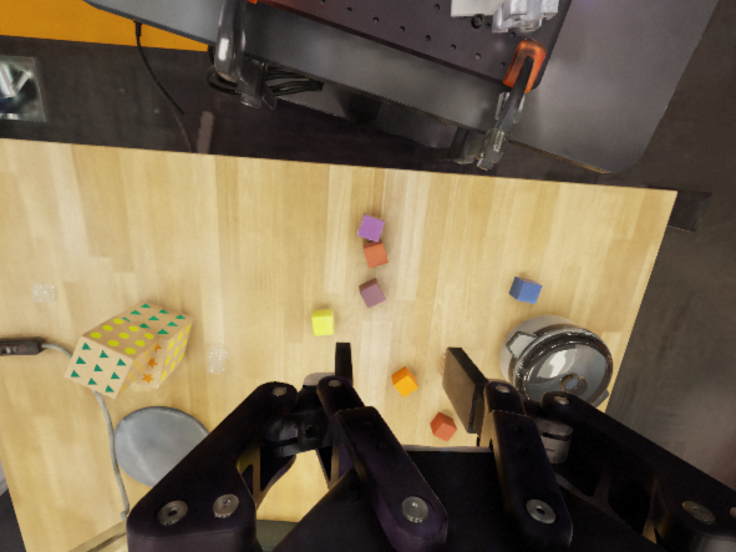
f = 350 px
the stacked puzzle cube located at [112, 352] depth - 34 centimetres
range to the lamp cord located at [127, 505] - 44 centimetres
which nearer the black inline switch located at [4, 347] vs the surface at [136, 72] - the black inline switch located at [4, 347]
